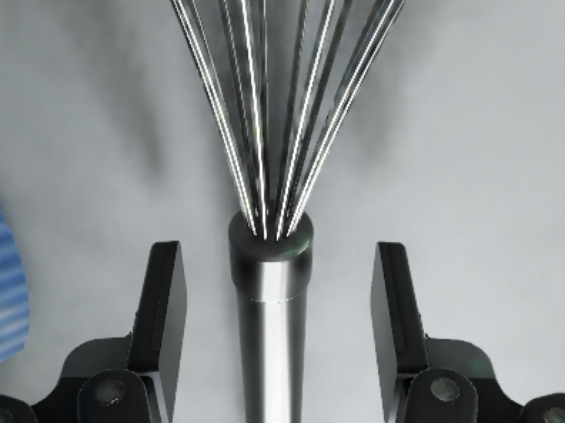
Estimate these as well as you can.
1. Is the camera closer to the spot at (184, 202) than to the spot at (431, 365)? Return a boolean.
False
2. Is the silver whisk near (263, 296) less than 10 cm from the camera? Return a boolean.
False
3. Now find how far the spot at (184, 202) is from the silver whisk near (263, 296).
3.5 cm.
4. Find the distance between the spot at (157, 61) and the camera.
14.1 cm.
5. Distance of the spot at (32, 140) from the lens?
15.2 cm.
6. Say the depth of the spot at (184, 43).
13.8 cm.
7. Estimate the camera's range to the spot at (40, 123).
14.9 cm.
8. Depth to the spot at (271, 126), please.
15.1 cm.
